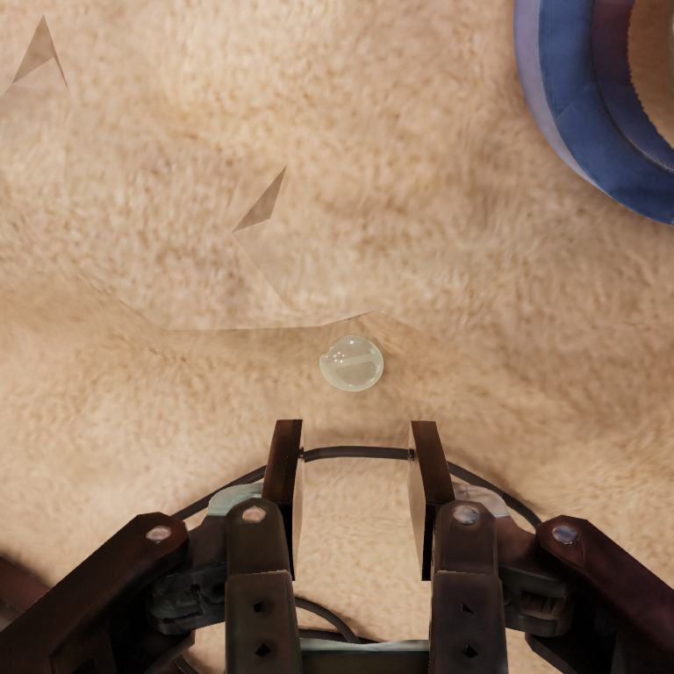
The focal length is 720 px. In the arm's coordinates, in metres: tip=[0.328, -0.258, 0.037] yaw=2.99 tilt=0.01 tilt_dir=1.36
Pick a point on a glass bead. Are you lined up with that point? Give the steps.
Glass bead: pixel (346, 371)
Going straight down, the gripper lands at: (351, 387)
Error right in the picture ≈ -0.002 m
Error up in the picture ≈ 0.006 m
Picture right, in the arm's axes = (cos(yaw), sin(yaw)) = (cos(2.99), sin(2.99)) = (-0.989, 0.151)
Picture up, in the arm's axes = (-sin(yaw), cos(yaw)) = (-0.151, -0.989)
Move = error right · picture right + error up · picture up = -0.002 · (-0.989, 0.151) + 0.006 · (-0.151, -0.989) = (0.001, -0.006) m
Goal = tip + move = (0.328, -0.258) + (0.001, -0.006) = (0.329, -0.264) m
Distance to move = √(0.001² + (-0.006)²) = 0.006 m
Lined up (within 0.02 m)? 0.006 < 0.02, so yes
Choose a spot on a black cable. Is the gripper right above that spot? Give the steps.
Black cable: pixel (326, 453)
Going straight down, the gripper lands at: (351, 387)
Error right in the picture ≈ -0.008 m
Error up in the picture ≈ -0.020 m
Picture right, in the arm's axes = (cos(yaw), sin(yaw)) = (cos(2.99), sin(2.99)) = (-0.989, 0.151)
Picture up, in the arm's axes = (-sin(yaw), cos(yaw)) = (-0.151, -0.989)
Move = error right · picture right + error up · picture up = -0.008 · (-0.989, 0.151) + (-0.020) · (-0.151, -0.989) = (0.011, 0.019) m
Goal = tip + move = (0.328, -0.258) + (0.011, 0.019) = (0.339, -0.239) m
Distance to move = √(0.011² + 0.019²) = 0.022 m
Lined up (within 0.02 m)? 0.022 ≥ 0.02, so no
